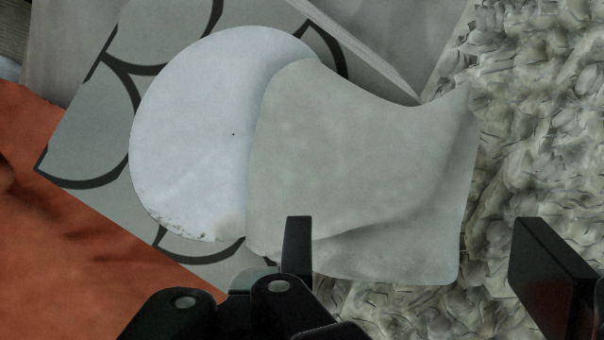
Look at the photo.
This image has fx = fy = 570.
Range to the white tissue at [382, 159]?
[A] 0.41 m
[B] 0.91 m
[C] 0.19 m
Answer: [C] 0.19 m
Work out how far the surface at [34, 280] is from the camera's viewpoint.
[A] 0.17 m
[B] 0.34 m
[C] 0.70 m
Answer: [B] 0.34 m
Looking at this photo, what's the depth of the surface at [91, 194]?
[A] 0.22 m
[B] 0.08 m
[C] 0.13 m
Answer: [A] 0.22 m
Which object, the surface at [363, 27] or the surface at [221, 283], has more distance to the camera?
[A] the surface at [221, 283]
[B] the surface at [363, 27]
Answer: [B] the surface at [363, 27]
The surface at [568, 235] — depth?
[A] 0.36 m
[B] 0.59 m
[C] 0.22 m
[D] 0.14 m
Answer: [C] 0.22 m
